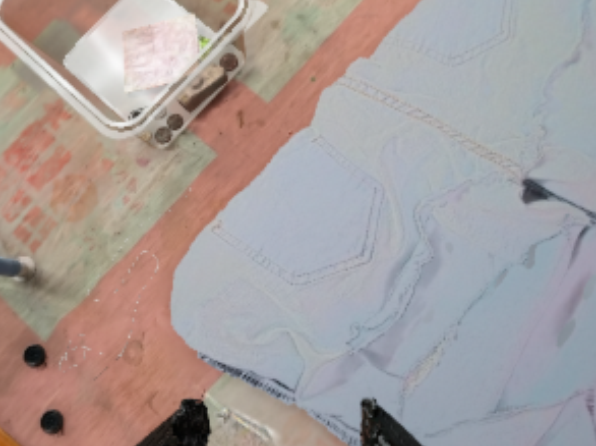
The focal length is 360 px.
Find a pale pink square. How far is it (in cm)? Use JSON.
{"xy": [149, 51], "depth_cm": 35.3}
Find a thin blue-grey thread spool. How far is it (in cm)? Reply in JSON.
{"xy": [11, 267], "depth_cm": 31.4}
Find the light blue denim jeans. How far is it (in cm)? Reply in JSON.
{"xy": [584, 115], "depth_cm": 29.2}
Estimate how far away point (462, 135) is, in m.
0.301
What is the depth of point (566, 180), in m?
0.286
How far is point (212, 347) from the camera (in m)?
0.300
